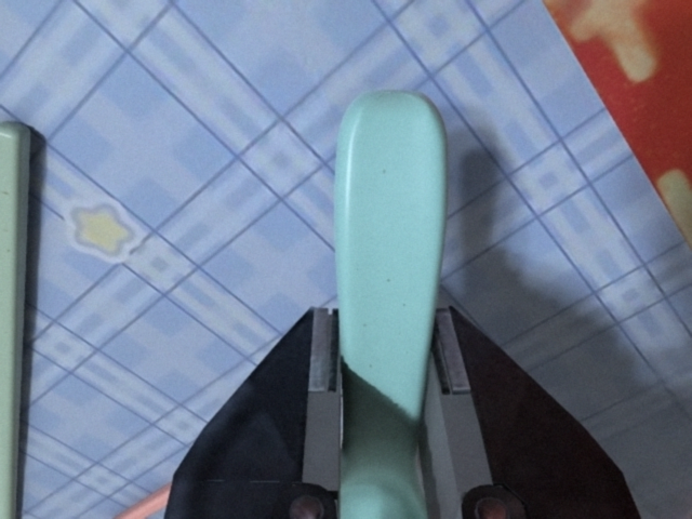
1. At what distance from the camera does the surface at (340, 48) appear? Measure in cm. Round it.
Roughly 13 cm.
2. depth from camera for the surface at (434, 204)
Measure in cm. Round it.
Roughly 8 cm.
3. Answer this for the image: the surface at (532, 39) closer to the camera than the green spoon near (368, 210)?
No.
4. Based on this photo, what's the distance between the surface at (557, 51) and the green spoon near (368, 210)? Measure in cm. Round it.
Roughly 8 cm.
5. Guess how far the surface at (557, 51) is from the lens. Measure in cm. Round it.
Roughly 13 cm.
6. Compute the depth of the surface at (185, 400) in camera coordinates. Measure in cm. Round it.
Roughly 19 cm.
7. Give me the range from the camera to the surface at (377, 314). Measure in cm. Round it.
Roughly 9 cm.
